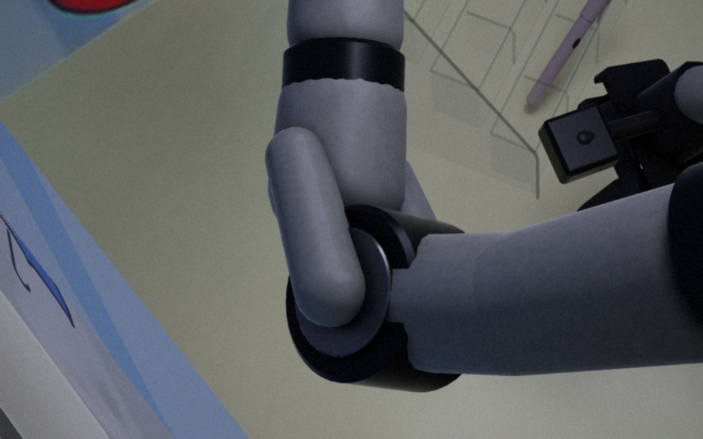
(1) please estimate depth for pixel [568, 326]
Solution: 83.2 centimetres
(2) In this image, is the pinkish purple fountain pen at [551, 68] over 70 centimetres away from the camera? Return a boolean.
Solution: True
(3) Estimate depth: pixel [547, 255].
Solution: 84.0 centimetres
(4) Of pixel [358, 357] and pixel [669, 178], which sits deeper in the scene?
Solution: Pixel [669, 178]
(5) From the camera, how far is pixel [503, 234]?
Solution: 88.1 centimetres
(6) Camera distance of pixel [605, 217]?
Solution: 82.8 centimetres
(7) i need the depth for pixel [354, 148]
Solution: 95.0 centimetres
